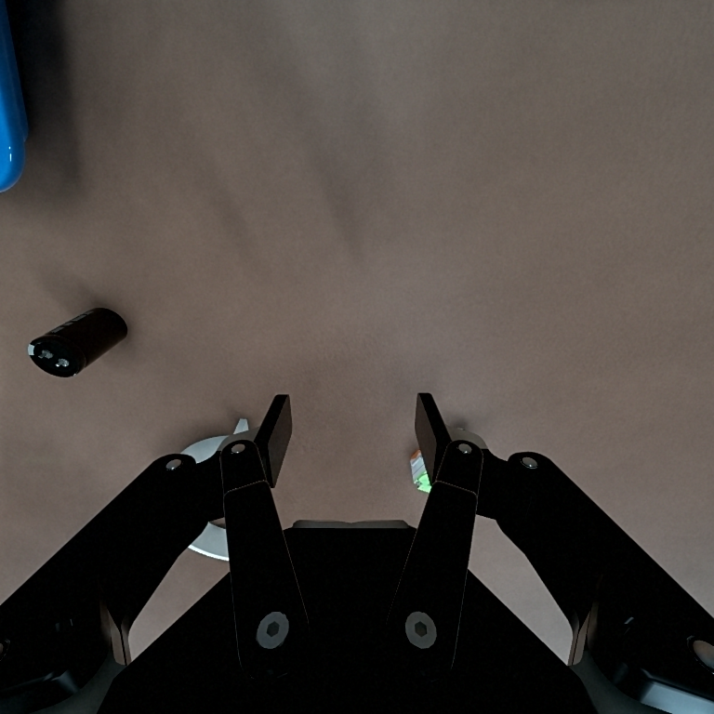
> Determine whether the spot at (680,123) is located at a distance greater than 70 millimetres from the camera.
Yes
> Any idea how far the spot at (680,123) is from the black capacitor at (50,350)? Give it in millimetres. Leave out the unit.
373
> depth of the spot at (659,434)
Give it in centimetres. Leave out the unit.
29.0
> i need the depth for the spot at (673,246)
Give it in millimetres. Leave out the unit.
202
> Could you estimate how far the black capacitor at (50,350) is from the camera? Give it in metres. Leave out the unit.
0.178
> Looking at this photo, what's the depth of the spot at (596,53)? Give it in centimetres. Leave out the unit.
15.2
